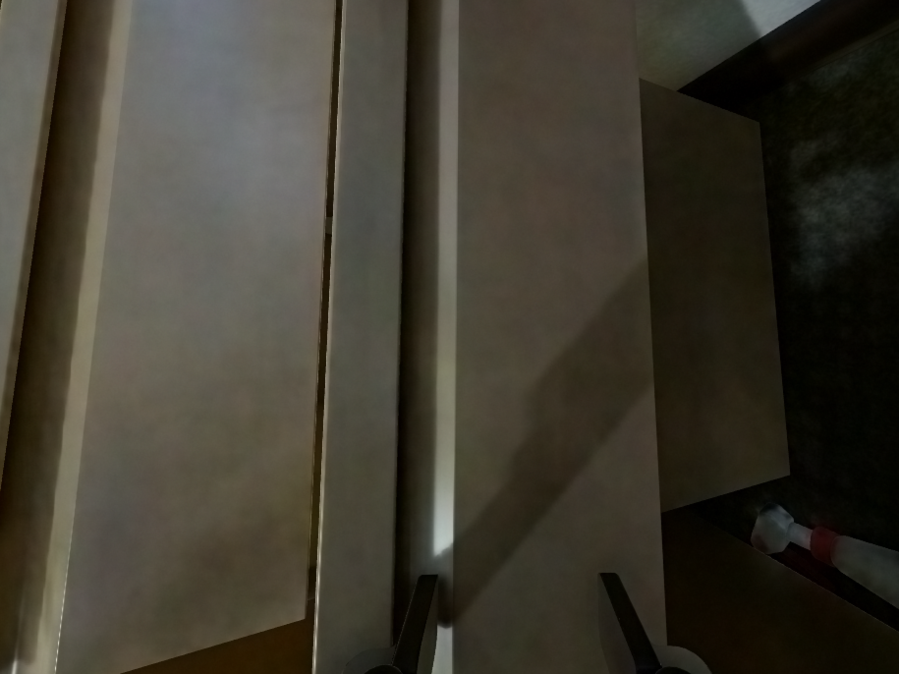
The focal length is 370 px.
(1) Do we move right or left to line up with the point at [294, 478]?
Solution: left
(2) From the gripper's perspective, how far above or below its aim is the point at [136, 308], in mm?
Solution: up: 104 mm
(3) Is the point at [115, 350] leftwards compared to the claw?
Solution: yes
